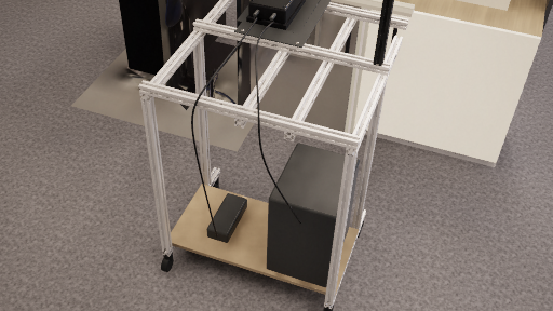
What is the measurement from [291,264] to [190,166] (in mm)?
578

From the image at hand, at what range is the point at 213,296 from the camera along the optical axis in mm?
1687

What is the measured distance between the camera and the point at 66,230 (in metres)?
1.830

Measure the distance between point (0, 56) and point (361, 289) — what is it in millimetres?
1597

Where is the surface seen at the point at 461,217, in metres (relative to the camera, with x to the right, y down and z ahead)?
(0.540, 0.181, 1.911)

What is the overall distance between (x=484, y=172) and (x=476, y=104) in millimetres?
247

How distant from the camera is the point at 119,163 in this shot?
79.94 inches

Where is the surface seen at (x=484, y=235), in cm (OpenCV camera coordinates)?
(59.1, 22.9, 186.3)

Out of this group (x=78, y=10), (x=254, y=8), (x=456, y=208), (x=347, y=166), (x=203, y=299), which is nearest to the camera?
(x=347, y=166)

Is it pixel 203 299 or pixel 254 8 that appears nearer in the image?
pixel 254 8

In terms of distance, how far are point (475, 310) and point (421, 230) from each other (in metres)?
0.281

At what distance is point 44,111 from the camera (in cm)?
220.0

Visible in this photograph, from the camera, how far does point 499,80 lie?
1850 mm

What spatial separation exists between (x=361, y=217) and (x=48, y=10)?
166.6 cm

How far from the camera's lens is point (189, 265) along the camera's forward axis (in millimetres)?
1757

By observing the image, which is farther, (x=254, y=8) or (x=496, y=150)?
(x=496, y=150)

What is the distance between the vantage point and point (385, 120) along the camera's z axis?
2.084 m

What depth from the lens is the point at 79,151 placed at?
6.771ft

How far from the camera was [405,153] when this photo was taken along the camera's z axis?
210.3cm

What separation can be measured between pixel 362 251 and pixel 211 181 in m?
0.467

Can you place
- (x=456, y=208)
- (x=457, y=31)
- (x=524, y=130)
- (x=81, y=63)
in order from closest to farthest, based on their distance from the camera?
(x=457, y=31) → (x=456, y=208) → (x=524, y=130) → (x=81, y=63)

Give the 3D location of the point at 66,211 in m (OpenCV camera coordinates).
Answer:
(-0.603, 0.160, 1.882)

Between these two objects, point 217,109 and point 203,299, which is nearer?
point 217,109
